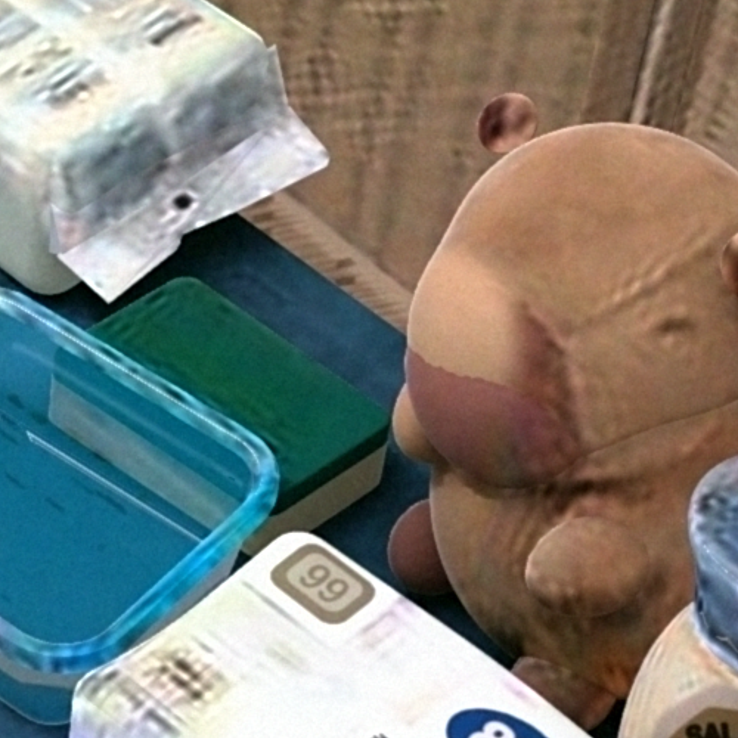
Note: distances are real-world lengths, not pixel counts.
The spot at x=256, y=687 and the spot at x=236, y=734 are 0.7in apart.
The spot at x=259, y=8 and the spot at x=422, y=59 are 5.0in apart.
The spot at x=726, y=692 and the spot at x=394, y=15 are 43.2in apart.
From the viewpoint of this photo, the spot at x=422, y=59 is 78.7in away.
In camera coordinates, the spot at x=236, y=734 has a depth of 36.0in.
